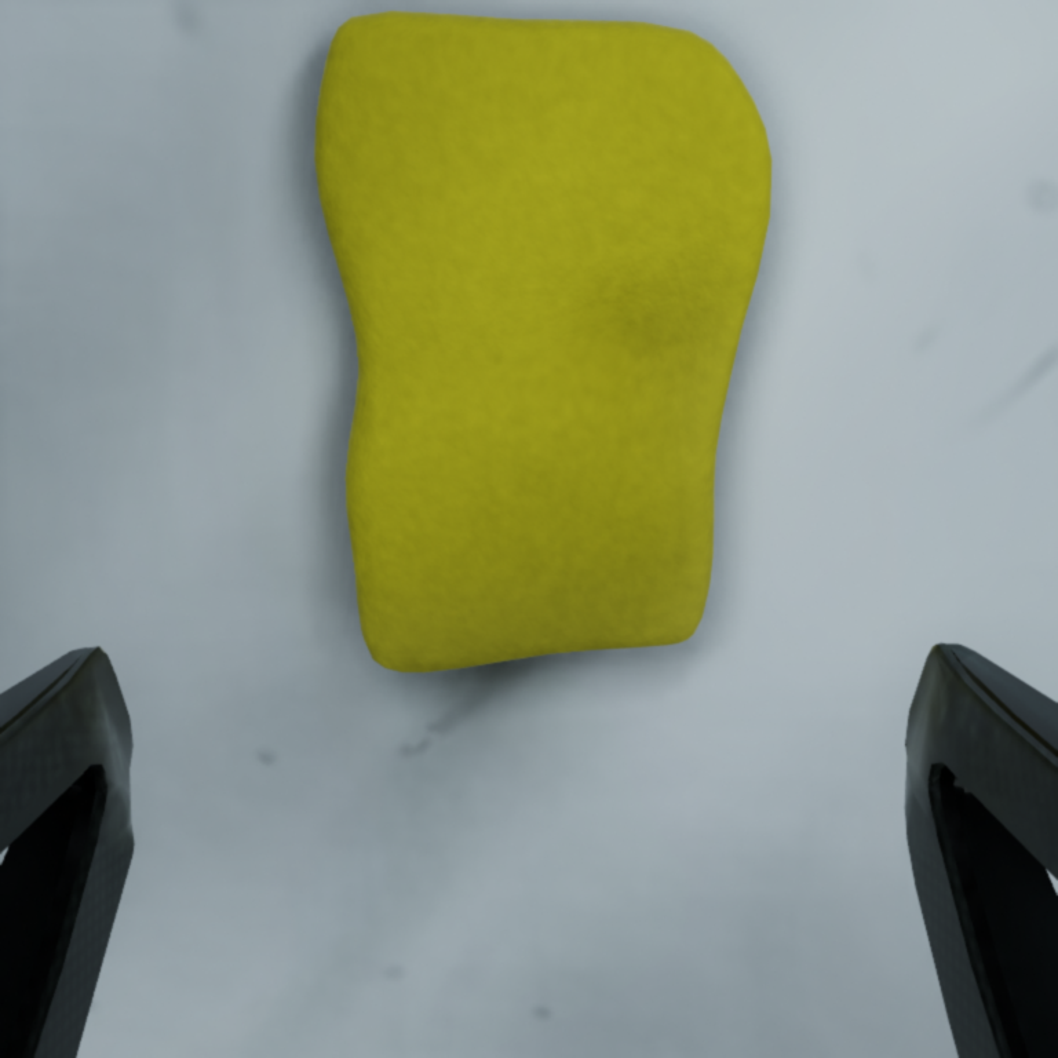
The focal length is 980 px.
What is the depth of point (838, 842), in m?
0.20
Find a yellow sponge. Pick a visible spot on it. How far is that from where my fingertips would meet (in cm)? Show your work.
Where the fingertips would meet: pixel (513, 698), depth: about 10.4 cm
Yellow sponge: pixel (509, 299), depth: about 13.7 cm
Forward = object depth - fingertip depth = 13.7 - 10.4 = 3.3 cm
Right of the fingertips: about -0.1 cm
Down from the fingertips: about -5.0 cm
Straight-line distance = sqrt(forward^2 + right^2 + down^2) = sqrt(3.3^2 + (-0.1)^2 + (-5.0)^2) = 6.0 cm
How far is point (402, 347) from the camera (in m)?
0.14
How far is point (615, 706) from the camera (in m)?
0.18
